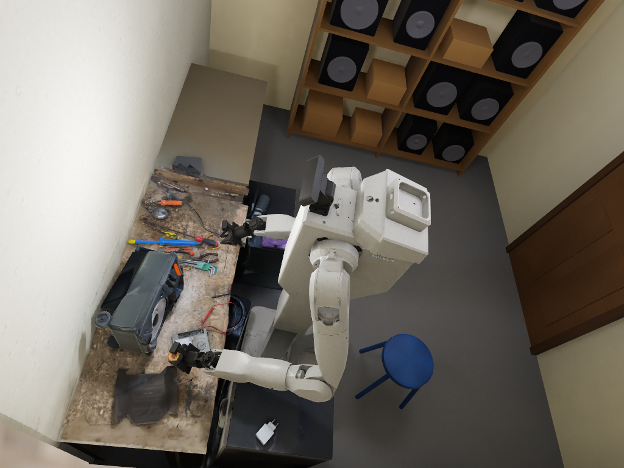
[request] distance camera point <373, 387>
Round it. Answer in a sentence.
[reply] Point <373, 387> appears at a camera distance of 252 cm.
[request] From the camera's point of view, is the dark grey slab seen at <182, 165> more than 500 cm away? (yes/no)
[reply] no
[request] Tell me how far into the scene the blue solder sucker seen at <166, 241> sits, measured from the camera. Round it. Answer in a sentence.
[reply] From the viewpoint of this photo, the blue solder sucker seen at <166, 241> is 207 cm away.
